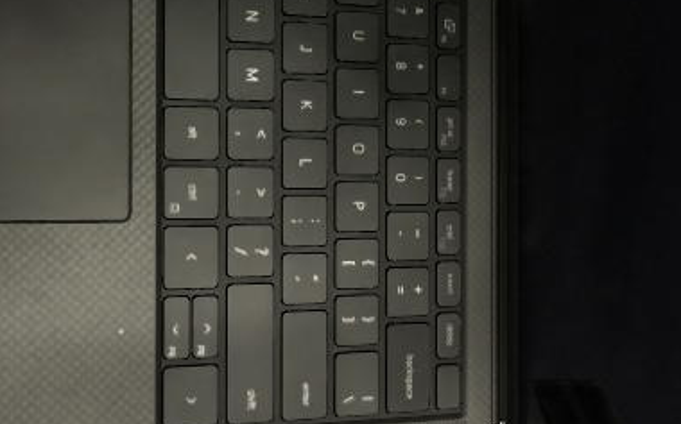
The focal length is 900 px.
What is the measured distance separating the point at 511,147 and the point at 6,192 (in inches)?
6.63

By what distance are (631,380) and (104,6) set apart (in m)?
0.191

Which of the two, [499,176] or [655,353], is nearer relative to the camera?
[655,353]

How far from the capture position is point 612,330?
25.0 centimetres

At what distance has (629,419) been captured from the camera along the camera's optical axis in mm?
241

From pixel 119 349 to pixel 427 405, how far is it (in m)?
0.105

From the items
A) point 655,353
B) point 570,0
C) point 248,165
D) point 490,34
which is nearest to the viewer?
point 655,353

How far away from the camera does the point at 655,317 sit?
22.8 centimetres

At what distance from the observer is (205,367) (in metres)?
0.290

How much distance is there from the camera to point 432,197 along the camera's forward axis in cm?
31.0

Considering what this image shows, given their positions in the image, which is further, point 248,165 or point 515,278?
point 515,278

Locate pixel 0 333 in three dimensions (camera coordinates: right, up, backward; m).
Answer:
(-0.102, -0.037, -0.274)

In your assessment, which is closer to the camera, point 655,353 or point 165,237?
point 655,353

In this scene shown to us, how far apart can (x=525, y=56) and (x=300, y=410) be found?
0.141 metres

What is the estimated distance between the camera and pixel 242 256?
0.959 ft

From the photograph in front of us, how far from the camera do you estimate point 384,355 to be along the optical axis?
307mm

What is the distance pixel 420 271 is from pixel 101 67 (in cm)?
12.4

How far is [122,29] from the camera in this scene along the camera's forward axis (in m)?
0.281

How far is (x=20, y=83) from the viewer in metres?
0.274

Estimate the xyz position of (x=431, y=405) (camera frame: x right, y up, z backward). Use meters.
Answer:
(0.031, -0.067, -0.311)

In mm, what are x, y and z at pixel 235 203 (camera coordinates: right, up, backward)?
(-34, 3, -291)

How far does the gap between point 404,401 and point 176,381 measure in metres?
0.077

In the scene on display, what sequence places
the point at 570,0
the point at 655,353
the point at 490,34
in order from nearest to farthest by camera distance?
the point at 655,353 → the point at 570,0 → the point at 490,34
